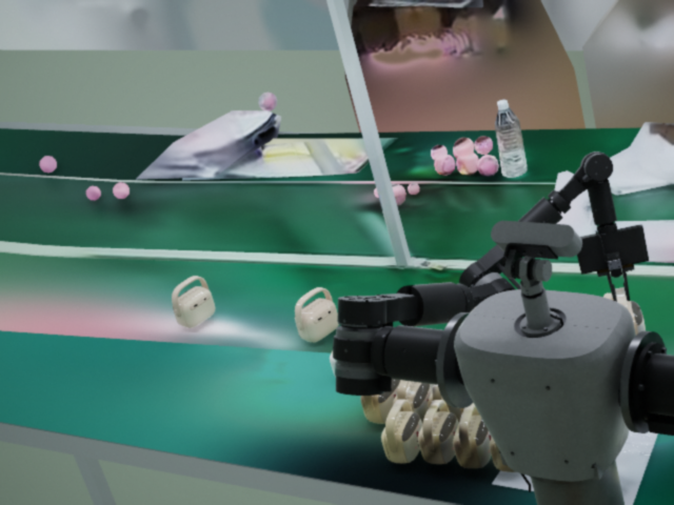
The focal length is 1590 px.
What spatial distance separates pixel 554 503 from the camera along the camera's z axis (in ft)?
9.511

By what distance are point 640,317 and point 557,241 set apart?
72.9 centimetres

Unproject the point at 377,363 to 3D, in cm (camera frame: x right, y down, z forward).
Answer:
(7.6, 20.8, 298.1)

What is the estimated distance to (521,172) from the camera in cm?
448.6

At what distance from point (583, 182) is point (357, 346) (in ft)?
2.151

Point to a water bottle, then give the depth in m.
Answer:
[507,156], 4.461 m

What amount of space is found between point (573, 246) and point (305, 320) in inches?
53.70

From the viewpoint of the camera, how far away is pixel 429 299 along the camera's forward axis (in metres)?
3.118

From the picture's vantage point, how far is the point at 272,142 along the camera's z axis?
196.99 inches

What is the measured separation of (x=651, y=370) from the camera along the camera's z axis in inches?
105.60

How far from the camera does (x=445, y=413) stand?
3.469 meters

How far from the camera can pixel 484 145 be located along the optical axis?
446.9cm

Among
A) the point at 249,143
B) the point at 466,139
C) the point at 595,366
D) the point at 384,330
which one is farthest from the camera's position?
the point at 249,143

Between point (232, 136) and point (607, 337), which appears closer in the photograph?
point (607, 337)

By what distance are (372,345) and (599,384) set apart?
48.5cm

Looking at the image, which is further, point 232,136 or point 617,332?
point 232,136

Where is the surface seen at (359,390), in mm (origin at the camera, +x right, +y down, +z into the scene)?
(43, 262, 3011)

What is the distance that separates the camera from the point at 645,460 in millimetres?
3296
